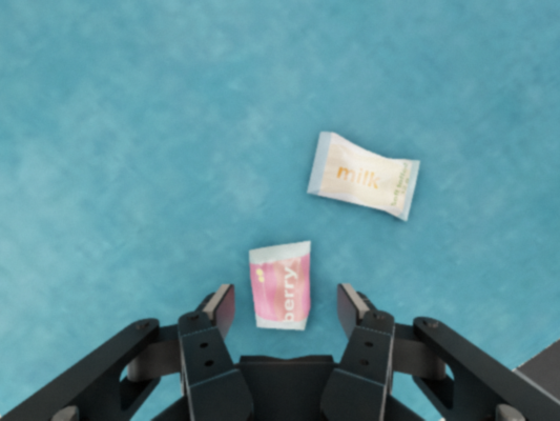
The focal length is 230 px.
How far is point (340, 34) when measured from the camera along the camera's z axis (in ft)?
0.517

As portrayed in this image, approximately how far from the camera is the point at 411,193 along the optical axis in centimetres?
15.6

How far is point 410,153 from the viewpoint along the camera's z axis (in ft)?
0.528

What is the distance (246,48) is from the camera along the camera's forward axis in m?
0.160

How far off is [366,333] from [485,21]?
21.9 cm

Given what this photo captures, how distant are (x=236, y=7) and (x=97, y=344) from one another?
26.1 centimetres

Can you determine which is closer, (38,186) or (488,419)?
(488,419)

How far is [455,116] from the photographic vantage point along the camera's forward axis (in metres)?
0.159

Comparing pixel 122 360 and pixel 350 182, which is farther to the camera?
pixel 350 182

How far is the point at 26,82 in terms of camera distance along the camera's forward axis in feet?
0.540

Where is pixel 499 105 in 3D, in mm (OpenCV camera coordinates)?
(154, -73, 158)

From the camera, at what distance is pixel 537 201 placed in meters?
0.160

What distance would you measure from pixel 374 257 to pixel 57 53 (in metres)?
0.264

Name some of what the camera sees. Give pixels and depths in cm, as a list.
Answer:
- pink wrapped candy (278, 289): 15.4 cm

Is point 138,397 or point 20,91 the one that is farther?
point 20,91

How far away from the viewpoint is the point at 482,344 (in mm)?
167

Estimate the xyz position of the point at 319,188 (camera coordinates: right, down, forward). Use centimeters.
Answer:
(2.7, -1.4, 15.3)

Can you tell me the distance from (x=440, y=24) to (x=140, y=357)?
0.255 m
